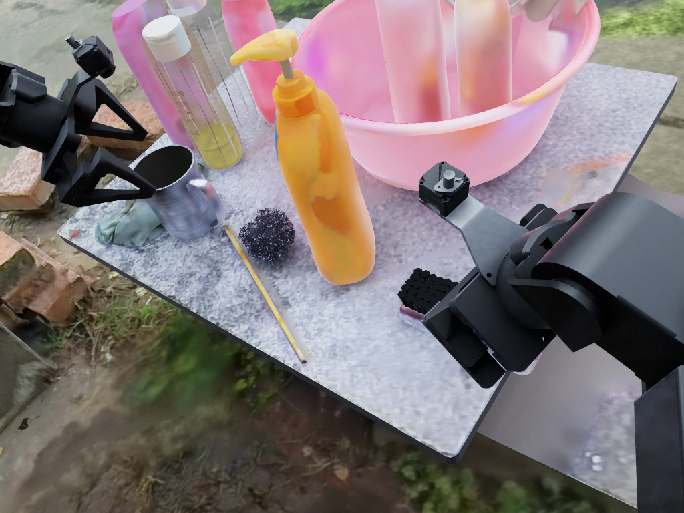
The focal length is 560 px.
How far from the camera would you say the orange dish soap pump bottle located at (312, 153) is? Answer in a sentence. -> The camera is separated from the orange dish soap pump bottle located at (312, 153) by 47.8cm.
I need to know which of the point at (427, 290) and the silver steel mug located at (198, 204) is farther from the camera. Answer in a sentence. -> In terms of distance to the camera, between the point at (427, 290) and the silver steel mug located at (198, 204) the larger belongs to the silver steel mug located at (198, 204).
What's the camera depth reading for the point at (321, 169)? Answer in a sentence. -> The z-distance from the camera to the point at (321, 169) is 48.6cm.
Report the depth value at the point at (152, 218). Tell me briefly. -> Measured from the camera, the point at (152, 218) is 73.8cm away.
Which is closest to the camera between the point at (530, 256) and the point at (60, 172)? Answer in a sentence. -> Of the point at (530, 256) and the point at (60, 172), nearest the camera position is the point at (530, 256).
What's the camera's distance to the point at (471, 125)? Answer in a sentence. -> The range from the camera to the point at (471, 125) is 53.3cm.
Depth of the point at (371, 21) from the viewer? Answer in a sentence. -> From where the picture was taken, the point at (371, 21) is about 77.0cm away.
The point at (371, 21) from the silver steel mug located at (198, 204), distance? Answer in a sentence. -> The point at (371, 21) and the silver steel mug located at (198, 204) are 34.6cm apart.
